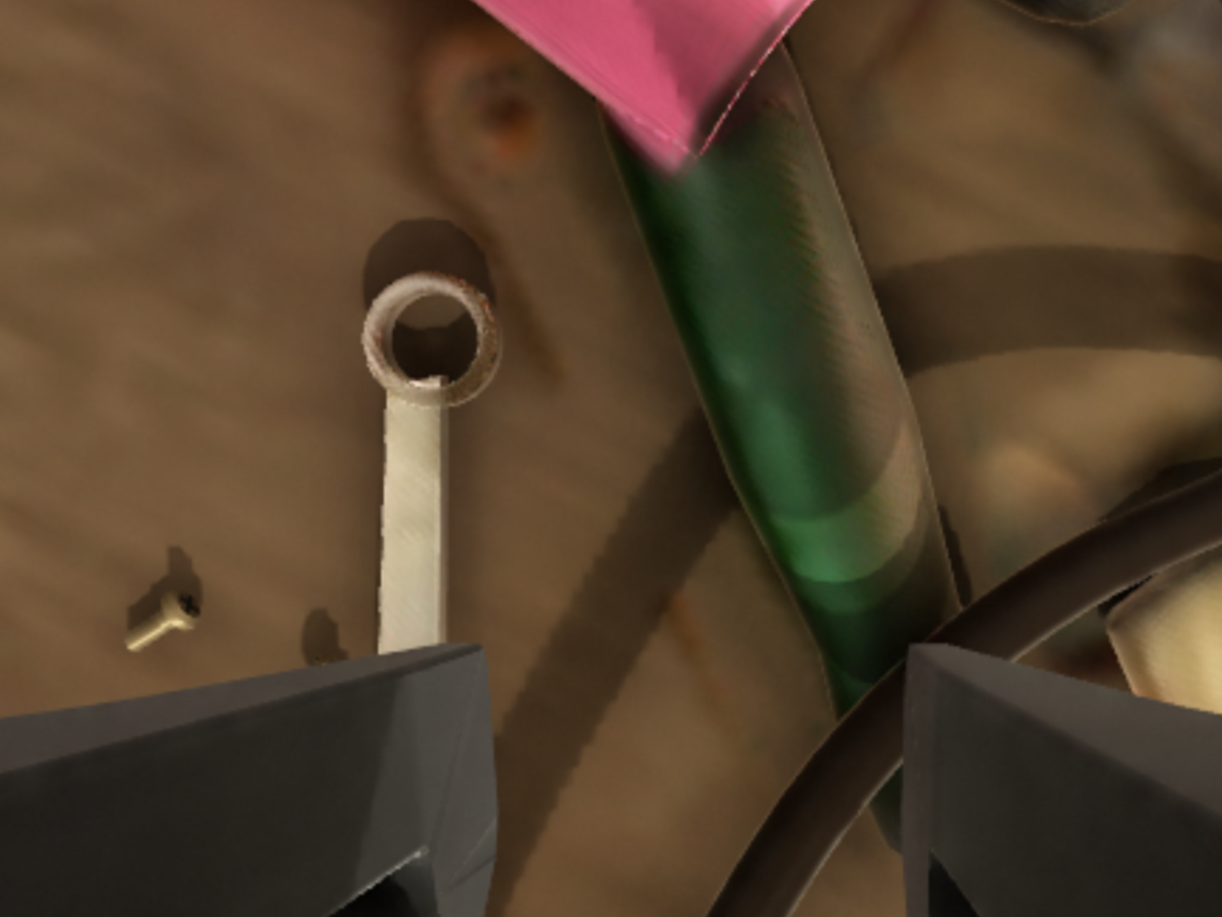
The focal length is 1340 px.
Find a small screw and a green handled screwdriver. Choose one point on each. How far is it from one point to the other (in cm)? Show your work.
Small screw: at (184, 608), depth ≈ 13.6 cm
Green handled screwdriver: at (757, 280), depth ≈ 12.2 cm
Gap in the image plane ≈ 6.6 cm
Depth gap = 13.6 - 12.2 = 1.4 cm
Straight-line distance = √(gap in the image plane² + depth gap²) = √(6.6² + 1.4²) = 6.7 cm
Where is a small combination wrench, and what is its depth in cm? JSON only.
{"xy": [404, 520], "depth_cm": 13.6}
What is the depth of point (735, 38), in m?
0.115
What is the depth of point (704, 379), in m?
0.127
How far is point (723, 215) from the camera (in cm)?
12.2
